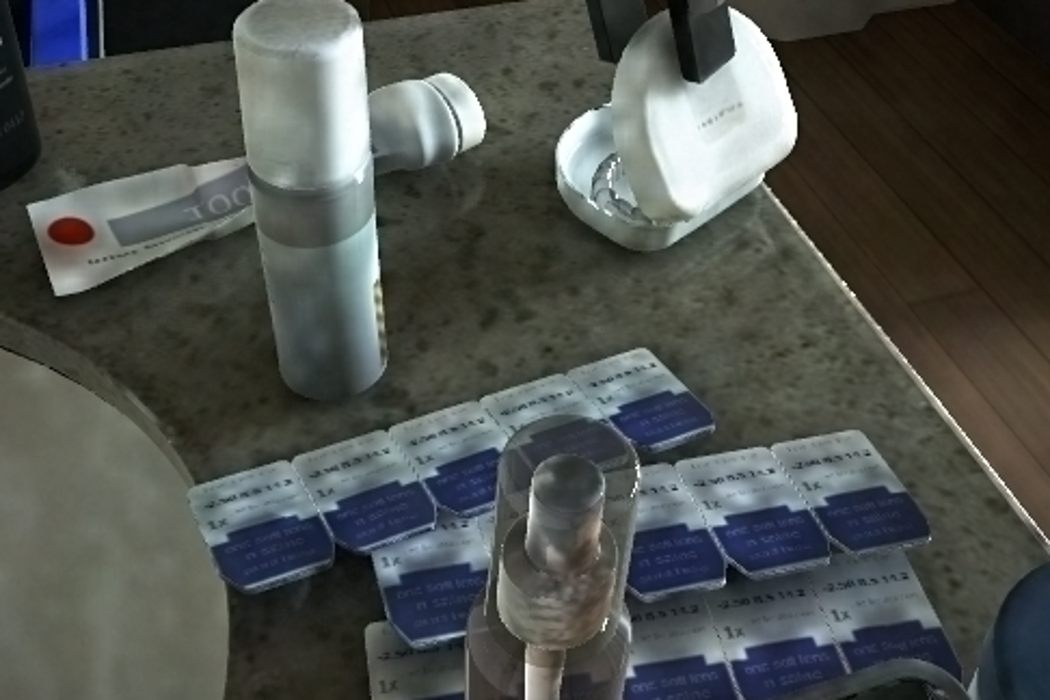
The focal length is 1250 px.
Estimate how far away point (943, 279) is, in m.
1.816
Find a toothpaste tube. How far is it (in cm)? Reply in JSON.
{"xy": [96, 253], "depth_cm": 41.7}
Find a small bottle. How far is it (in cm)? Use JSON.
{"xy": [327, 338], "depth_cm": 36.8}
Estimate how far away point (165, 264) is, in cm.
43.2
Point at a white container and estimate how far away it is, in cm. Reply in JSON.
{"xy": [677, 128], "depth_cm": 41.9}
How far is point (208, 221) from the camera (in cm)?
43.6
